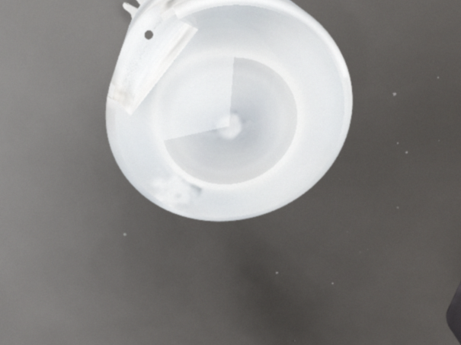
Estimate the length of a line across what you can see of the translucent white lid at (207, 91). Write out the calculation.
True span ≈ 5.9 cm
Edge pixels: (112, 75), (351, 116)
Span in the image = √((351 − 112)² + (116 − 75)²) = 242 px
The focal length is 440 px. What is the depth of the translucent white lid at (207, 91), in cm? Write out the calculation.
Distance = focal length × true span ÷ span in the image = 440 × 5.9 ÷ 242 = 10.7 cm
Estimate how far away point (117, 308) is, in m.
0.206
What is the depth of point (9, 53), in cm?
14.3
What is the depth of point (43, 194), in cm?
17.2
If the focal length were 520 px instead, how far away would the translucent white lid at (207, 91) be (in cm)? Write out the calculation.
Distance = focal length × true span ÷ span in the image = 520 × 5.9 ÷ 242 = 12.7 cm
